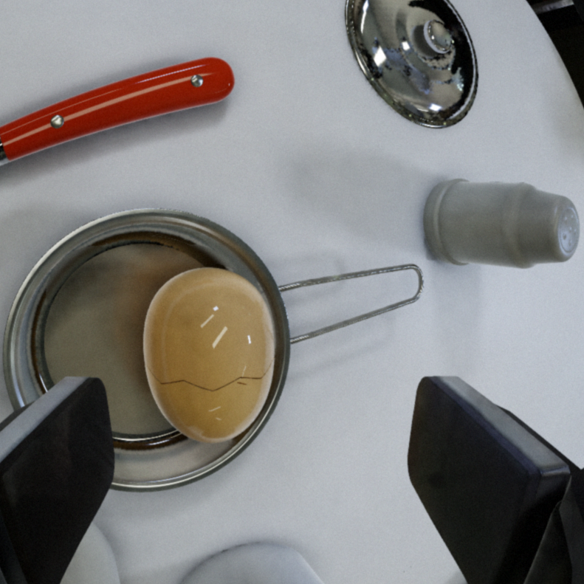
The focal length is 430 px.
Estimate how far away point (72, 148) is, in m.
0.135
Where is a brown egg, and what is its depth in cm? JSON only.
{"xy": [221, 423], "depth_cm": 13.6}
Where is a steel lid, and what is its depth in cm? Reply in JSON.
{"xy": [433, 70], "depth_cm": 17.5}
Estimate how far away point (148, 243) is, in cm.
15.4
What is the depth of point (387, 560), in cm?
25.8
